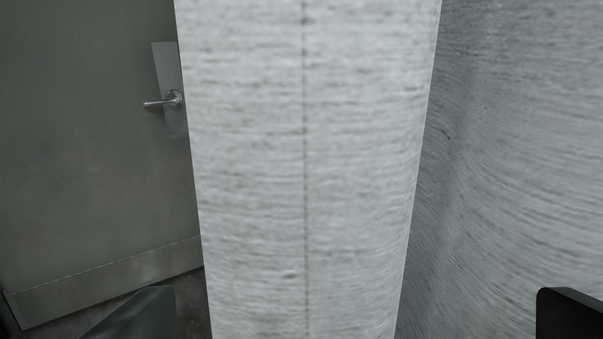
Is point (599, 229) found on the right side of the jaws from the camera's view? Yes or no?
Answer:
yes
Would moving the gripper 20 millimetres in its pointing direction leave it still before point (334, 199)? Yes or no?
Answer:
no
Can you confirm the jaws are lined up with point (361, 245) to within 30 millimetres? Yes or no?
Answer:
yes
What's the distance from my viewpoint to point (361, 245)? Answer in a sentence.
Answer:
Relative to the camera, point (361, 245) sits at a depth of 108 millimetres.
In the hand cam, gripper up or down to aim squarely at point (599, 229)? Answer in a sentence.
Answer:
In my own camera frame, to point at point (599, 229) I have to go up.
How far must the jaws travel forward to reach the level of point (599, 229)? Answer in a sentence.
Answer:
To be level with point (599, 229), the gripper must still advance 38 millimetres.
